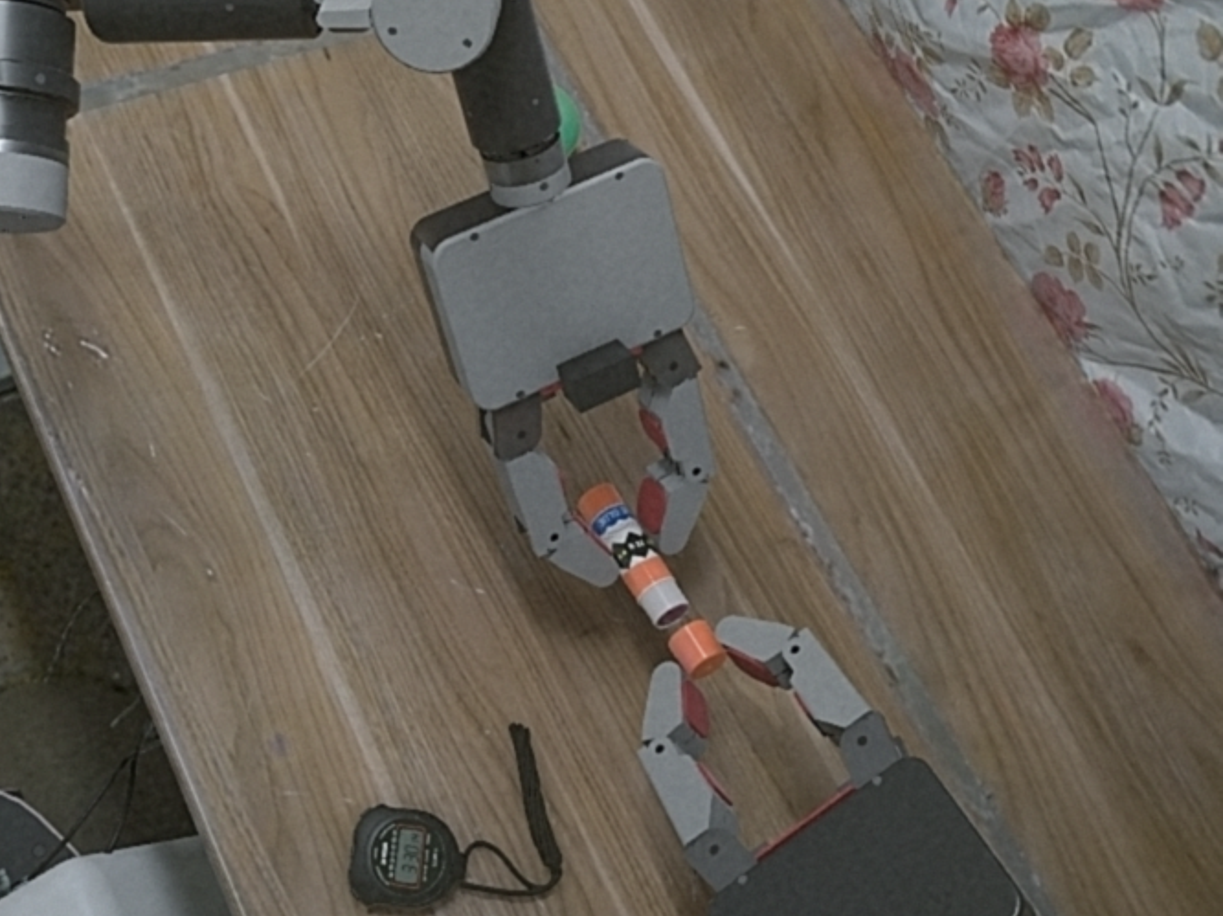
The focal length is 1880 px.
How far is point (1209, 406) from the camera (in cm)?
134.8
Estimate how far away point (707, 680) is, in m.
1.260
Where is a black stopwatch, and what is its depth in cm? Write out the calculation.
Position in the image: (404, 856)
Endpoints: (350, 853), (466, 864)
Size in the image = √((466 − 350)² + (864 − 853)²) = 117 px
Actual size ≈ 7.1 cm
Distance = focal length × actual size ÷ size in the image = 1880 × 7.1 ÷ 117 = 114.1 cm
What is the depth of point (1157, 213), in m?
1.296
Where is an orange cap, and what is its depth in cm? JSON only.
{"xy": [695, 659], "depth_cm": 111.8}
